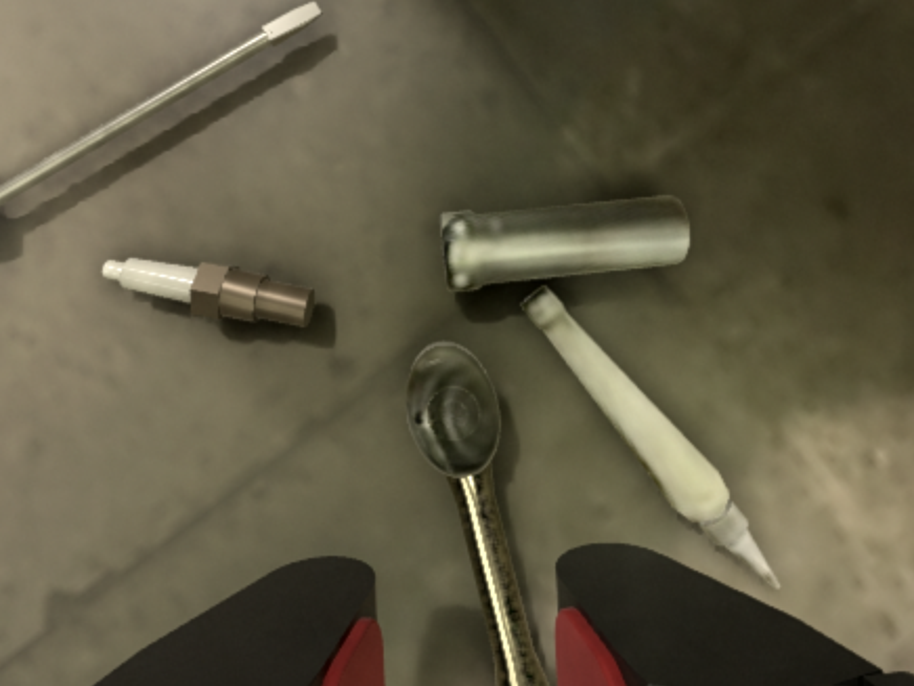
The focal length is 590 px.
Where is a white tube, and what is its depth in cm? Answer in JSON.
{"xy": [671, 447], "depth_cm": 18.7}
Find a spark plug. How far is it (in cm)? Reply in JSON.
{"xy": [267, 296], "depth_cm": 18.9}
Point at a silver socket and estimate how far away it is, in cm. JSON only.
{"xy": [554, 248], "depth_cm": 18.3}
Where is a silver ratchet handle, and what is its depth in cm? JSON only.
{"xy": [434, 414], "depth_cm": 18.0}
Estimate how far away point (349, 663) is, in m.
0.099
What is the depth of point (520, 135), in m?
0.209
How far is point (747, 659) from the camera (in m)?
0.091
